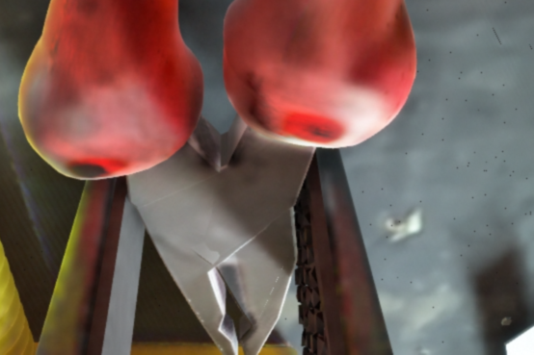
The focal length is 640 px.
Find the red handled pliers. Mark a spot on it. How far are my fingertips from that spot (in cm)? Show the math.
Where the fingertips would meet: at (218, 184), depth: about 12.5 cm
Red handled pliers: at (311, 53), depth: about 7.8 cm
Ahead = object depth - fingertip depth = 7.8 - 12.5 = -4.7 cm
Right of the fingertips: about 1.2 cm
Down from the fingertips: about -2.0 cm
Straight-line distance = sqrt(ahead^2 + right^2 + down^2) = sqrt((-4.7)^2 + 1.2^2 + (-2.0)^2) = 5.2 cm
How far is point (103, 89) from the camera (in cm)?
8.4
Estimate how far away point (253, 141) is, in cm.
9.8
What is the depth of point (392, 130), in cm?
14.0
